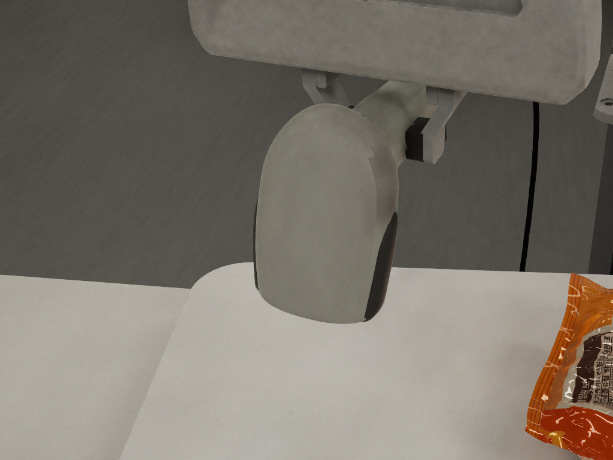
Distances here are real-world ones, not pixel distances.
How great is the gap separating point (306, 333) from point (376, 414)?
92mm

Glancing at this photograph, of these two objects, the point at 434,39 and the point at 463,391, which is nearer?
the point at 434,39

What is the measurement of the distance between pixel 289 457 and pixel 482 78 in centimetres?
25.6

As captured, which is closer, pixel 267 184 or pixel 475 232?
pixel 267 184

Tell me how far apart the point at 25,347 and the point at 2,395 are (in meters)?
0.05

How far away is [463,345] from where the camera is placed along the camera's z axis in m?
0.61

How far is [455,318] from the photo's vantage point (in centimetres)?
63.2

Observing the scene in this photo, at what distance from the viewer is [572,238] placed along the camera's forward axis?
2024mm

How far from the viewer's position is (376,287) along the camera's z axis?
40.7 centimetres

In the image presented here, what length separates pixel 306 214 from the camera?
405 millimetres

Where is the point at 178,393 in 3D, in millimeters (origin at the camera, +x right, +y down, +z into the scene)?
(-83, 105, 586)

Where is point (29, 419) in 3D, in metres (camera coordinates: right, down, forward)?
(-0.195, 0.133, 0.638)

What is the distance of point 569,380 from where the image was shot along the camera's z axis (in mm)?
499

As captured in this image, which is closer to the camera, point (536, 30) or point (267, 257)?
point (536, 30)

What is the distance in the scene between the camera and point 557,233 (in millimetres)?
2046

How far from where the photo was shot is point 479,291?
65.6cm

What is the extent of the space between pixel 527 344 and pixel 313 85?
0.25 meters
